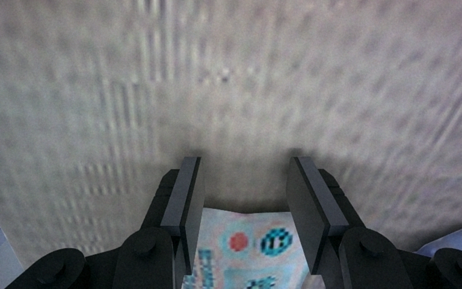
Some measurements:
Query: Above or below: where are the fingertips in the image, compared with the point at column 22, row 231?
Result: above
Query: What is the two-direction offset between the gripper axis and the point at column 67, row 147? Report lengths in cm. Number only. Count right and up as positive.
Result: -7.6, 1.0
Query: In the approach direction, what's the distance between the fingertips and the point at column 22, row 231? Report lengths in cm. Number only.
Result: 1.2
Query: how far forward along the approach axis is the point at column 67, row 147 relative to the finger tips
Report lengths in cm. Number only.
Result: 1.2
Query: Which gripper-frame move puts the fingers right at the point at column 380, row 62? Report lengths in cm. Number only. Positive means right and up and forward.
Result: 4.6, 4.4, 1.1
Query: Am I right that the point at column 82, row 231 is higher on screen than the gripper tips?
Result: no
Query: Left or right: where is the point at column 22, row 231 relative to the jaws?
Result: left
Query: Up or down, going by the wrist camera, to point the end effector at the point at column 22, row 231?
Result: down
